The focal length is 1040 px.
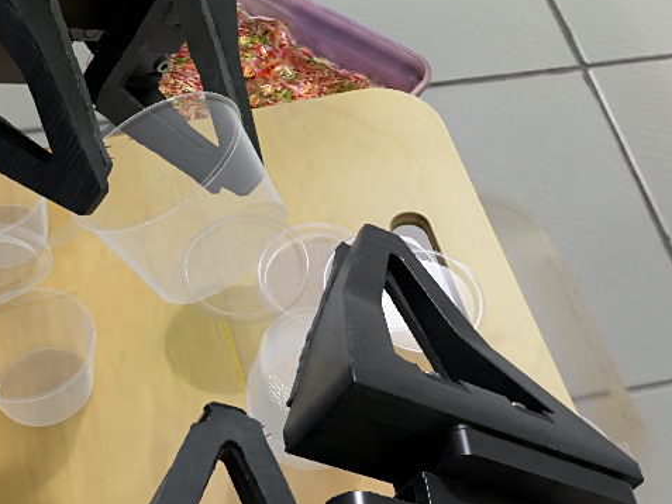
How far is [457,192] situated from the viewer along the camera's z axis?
1.629 feet

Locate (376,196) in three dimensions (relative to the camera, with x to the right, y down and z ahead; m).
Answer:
(0.020, -0.026, 0.494)

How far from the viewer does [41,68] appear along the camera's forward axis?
24.9 centimetres

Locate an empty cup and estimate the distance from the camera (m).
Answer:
(181, 148), 0.255 m

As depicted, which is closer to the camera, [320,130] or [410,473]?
[410,473]

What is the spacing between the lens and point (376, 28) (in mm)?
890

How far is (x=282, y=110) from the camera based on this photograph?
20.76 inches

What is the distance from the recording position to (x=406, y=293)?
0.232 metres

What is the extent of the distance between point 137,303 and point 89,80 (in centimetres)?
14.3

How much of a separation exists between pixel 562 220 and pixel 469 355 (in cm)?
57.6

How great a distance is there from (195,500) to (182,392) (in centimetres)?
18.3

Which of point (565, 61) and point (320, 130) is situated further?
point (565, 61)

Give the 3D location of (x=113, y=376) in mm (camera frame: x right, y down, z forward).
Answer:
(-92, 52, 435)

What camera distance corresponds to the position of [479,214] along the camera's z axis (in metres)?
0.488

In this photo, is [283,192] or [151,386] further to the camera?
[283,192]

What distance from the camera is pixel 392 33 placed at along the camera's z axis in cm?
88.7

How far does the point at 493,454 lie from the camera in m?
0.172

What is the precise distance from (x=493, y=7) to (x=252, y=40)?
23.8cm
